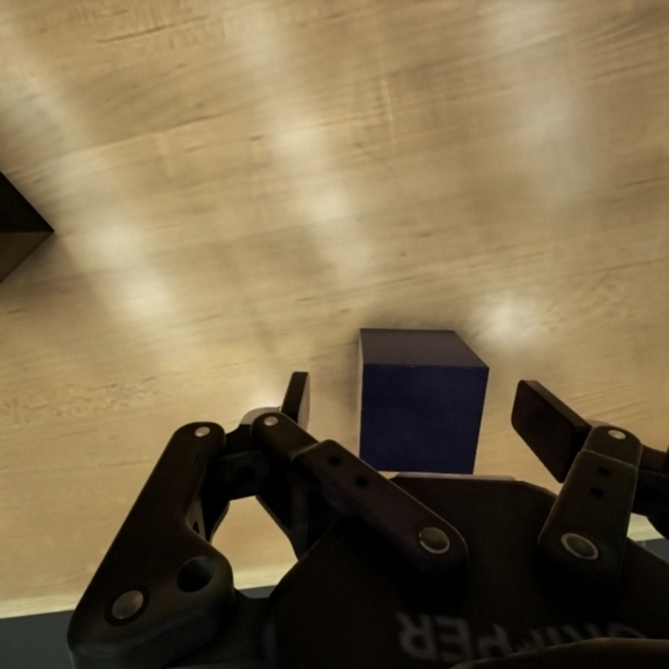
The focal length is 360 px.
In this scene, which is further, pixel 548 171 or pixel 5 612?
pixel 5 612

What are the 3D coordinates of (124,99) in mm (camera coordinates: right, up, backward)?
(-94, 105, -162)

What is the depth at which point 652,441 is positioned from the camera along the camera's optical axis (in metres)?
0.20

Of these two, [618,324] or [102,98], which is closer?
[102,98]

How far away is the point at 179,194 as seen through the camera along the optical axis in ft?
0.57

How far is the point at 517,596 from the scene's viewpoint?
61 mm

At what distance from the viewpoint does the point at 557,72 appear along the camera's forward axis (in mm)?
153

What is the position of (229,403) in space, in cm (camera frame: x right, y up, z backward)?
(-5.9, -3.9, -20.6)

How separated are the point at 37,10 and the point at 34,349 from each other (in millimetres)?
158

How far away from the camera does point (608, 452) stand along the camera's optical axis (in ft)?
0.32

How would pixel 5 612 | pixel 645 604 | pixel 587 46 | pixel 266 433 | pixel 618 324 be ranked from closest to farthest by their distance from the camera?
pixel 645 604 → pixel 266 433 → pixel 587 46 → pixel 618 324 → pixel 5 612

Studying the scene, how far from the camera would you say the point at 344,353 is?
19.4 cm

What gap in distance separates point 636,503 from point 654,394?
0.417 feet

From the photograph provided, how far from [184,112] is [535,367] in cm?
21.1

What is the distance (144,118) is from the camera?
0.16 m

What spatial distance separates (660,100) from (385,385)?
0.555 feet

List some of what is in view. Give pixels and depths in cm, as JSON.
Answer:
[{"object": "dark blue cube", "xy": [421, 377], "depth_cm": 14.2}]

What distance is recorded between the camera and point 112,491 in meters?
0.23
